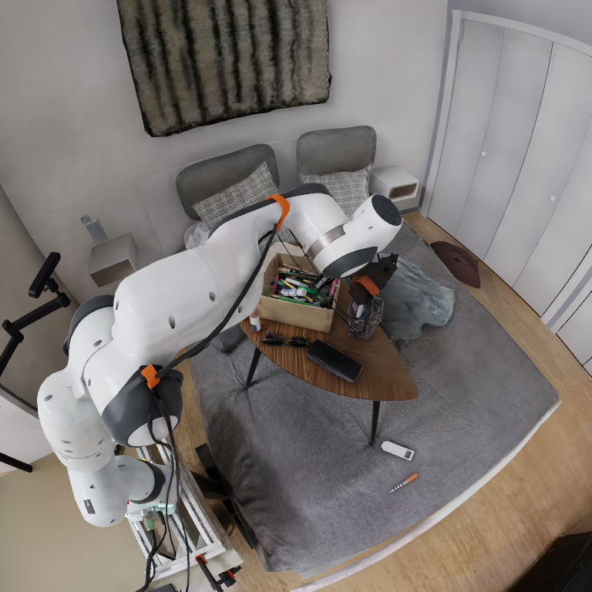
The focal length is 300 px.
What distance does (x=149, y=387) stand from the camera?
0.896 feet

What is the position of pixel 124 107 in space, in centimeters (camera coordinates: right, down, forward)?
(-96.1, -105.7, 126.6)

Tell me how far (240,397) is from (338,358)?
2.108 feet

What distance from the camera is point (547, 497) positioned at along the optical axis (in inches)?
41.99

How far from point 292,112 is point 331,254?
65.80 inches

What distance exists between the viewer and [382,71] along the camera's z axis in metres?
1.663

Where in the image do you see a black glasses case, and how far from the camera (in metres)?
(345, 367), 0.785 metres

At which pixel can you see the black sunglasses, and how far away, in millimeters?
(269, 341), 881 millimeters

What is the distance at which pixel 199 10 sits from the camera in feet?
3.306

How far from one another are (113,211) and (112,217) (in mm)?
47

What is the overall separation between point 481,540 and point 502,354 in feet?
3.439

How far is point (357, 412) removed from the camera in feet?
3.873

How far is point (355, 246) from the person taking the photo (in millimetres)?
479

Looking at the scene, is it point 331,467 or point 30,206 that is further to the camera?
point 30,206

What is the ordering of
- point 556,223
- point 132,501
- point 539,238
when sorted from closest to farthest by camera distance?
point 132,501
point 556,223
point 539,238

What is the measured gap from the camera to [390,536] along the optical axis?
2.744 ft

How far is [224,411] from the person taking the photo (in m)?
1.218

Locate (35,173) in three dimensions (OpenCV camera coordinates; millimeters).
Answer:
(-1574, -739, 1234)

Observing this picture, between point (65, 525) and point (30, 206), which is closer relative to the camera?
point (65, 525)
